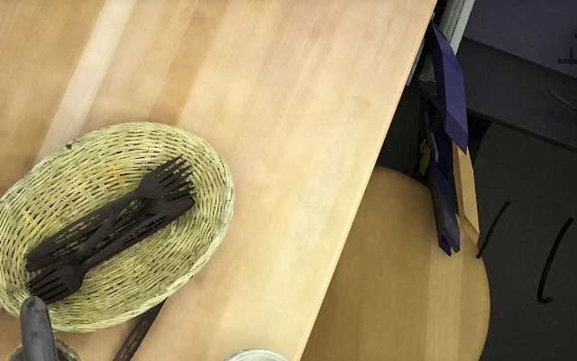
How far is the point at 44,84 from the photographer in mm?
1708

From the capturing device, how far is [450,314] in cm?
189.0

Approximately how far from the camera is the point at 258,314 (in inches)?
65.85

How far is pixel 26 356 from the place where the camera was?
138.2cm

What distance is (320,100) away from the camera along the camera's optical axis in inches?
68.20

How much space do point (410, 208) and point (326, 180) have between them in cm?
22.4

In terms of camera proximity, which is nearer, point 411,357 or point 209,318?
point 209,318

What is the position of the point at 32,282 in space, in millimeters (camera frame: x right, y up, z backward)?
(-224, -90, -1640)

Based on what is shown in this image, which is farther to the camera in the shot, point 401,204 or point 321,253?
point 401,204

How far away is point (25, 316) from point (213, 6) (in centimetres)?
46.2

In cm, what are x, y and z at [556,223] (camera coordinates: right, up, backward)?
(39.5, -6.3, -275.2)

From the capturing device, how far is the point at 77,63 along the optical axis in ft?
5.632

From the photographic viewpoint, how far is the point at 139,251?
1670 mm

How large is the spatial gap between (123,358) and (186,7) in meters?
0.335

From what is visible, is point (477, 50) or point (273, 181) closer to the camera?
point (273, 181)

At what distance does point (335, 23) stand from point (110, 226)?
11.57 inches

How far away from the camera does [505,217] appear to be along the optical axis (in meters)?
2.746
